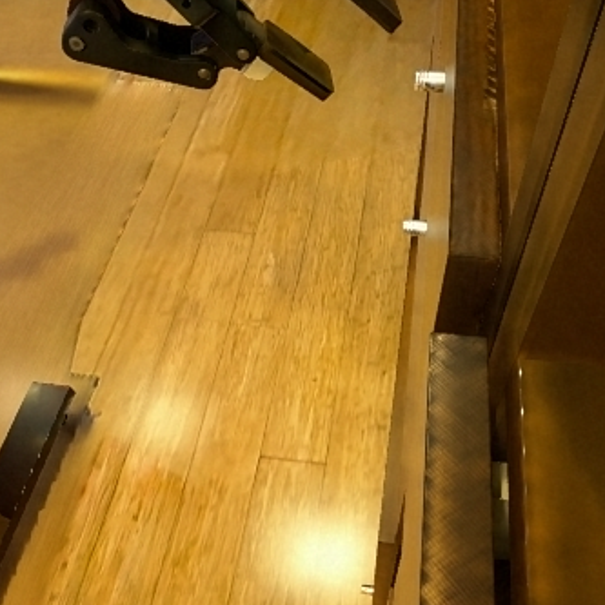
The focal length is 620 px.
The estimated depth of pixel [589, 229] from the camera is 0.1 m.
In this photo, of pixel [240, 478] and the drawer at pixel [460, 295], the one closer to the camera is the drawer at pixel [460, 295].
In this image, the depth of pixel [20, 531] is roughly 1.3 m.
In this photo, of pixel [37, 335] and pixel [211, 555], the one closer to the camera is pixel [211, 555].
